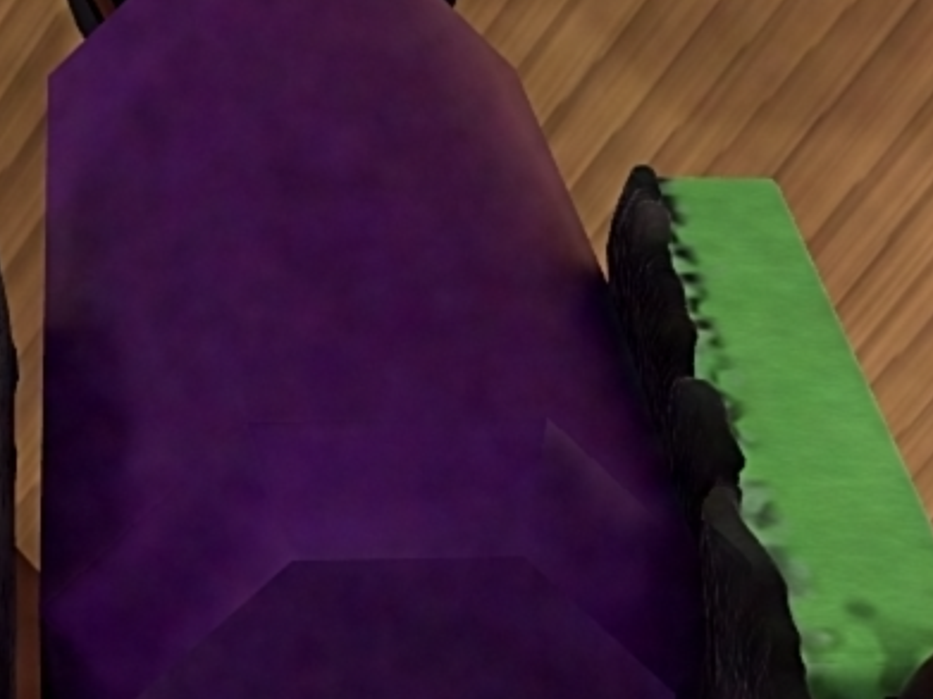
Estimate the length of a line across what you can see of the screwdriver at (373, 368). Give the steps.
Actual size ≈ 2.3 cm
Endpoints: (43, 368), (636, 368)
Size in pixels = 636 - 43 = 593 px
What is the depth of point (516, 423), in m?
0.095
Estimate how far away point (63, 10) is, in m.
0.185
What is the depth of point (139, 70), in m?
0.135
